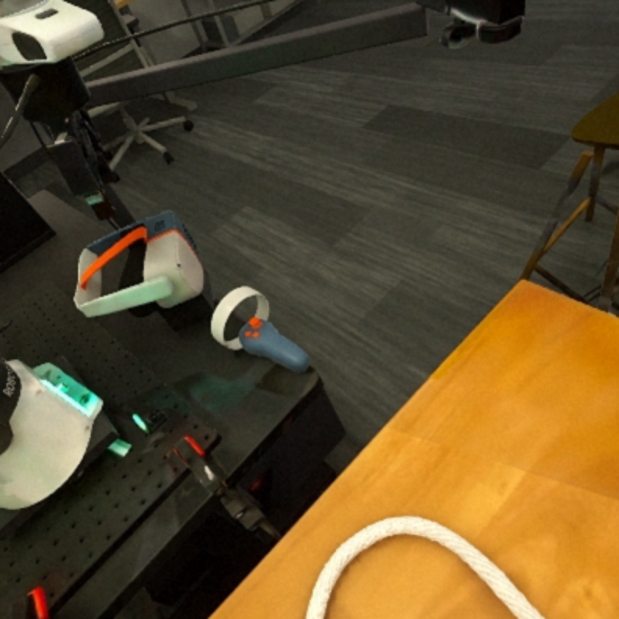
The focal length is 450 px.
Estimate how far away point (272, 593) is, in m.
0.443
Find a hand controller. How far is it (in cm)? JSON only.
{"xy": [261, 336], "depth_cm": 61.6}
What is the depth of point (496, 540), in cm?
41.7
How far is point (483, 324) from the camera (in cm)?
56.5
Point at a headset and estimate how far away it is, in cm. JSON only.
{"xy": [155, 264], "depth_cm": 61.0}
